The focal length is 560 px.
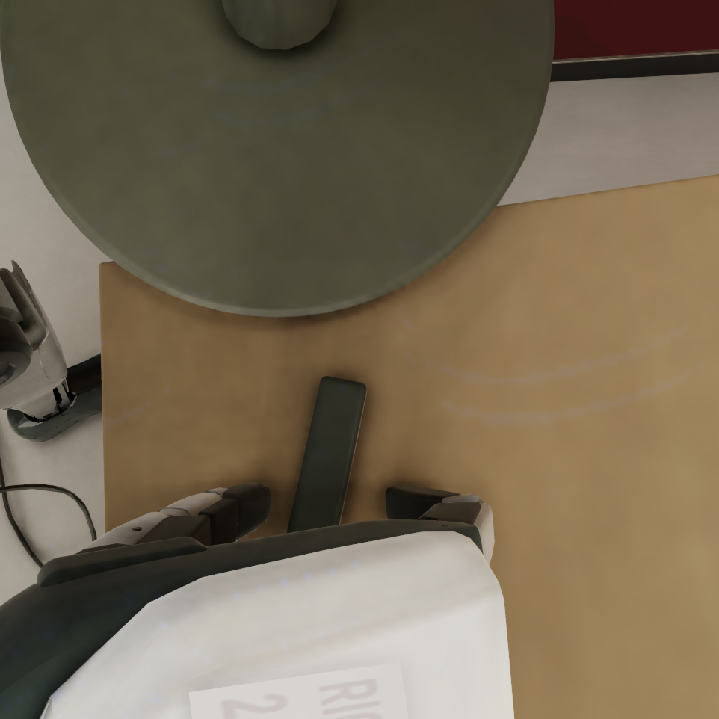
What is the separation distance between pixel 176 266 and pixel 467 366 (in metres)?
0.124

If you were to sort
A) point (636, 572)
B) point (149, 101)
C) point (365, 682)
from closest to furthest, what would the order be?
point (365, 682)
point (149, 101)
point (636, 572)

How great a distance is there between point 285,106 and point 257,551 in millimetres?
155

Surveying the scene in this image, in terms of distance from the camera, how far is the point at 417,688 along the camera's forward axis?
0.101 meters

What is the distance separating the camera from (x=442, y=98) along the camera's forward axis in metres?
0.207

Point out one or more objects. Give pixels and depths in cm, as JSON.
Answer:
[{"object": "dark rectangular bar", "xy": [341, 401], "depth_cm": 22.8}]

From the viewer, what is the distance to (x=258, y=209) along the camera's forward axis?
20.2 cm

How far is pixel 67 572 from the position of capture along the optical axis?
10.7 centimetres

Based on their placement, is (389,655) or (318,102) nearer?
(389,655)

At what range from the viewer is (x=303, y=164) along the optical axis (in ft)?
0.665

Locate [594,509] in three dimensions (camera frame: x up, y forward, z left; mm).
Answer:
(-60, 223, -94)

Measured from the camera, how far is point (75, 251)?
776 mm

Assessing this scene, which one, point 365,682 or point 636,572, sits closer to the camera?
point 365,682

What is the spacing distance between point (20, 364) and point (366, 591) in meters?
0.393

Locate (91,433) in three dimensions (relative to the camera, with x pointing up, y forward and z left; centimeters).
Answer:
(-9.5, 71.7, 34.7)

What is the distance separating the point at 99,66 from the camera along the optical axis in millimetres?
193

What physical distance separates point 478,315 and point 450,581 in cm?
15.0

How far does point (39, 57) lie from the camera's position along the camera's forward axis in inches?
7.51
